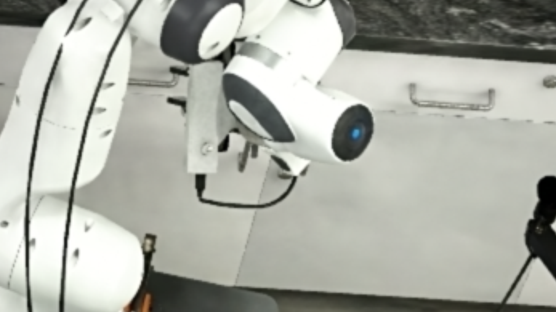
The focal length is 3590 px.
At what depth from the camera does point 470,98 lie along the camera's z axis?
14.781ft

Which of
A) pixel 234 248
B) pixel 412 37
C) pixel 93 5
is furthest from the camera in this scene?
pixel 234 248

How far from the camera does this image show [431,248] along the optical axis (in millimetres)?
4899

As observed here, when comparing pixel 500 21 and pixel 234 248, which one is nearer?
pixel 500 21

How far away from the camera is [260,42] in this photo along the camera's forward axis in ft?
13.34

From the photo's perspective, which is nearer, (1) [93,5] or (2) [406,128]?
(1) [93,5]

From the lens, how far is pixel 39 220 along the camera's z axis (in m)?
3.80

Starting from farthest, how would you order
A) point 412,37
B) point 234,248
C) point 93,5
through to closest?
1. point 234,248
2. point 412,37
3. point 93,5

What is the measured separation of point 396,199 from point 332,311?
41.0 cm

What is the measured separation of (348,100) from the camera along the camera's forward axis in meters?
4.08

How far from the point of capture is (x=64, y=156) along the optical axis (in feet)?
12.20

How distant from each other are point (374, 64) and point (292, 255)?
22.12 inches

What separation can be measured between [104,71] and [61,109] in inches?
2.96

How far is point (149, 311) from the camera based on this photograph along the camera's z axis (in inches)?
167.66

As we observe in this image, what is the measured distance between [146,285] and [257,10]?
1.824 ft

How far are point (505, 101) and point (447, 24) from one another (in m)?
0.19

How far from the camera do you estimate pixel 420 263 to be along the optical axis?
16.211ft

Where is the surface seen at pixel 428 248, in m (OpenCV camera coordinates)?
(0.206, 0.127, 4.899)

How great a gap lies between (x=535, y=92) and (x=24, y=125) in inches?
38.13

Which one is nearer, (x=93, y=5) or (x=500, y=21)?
(x=93, y=5)

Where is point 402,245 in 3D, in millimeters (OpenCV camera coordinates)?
(170, 122, 4891)

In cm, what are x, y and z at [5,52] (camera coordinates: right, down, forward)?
(-33.4, -12.8, 441.0)

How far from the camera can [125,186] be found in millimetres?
4738
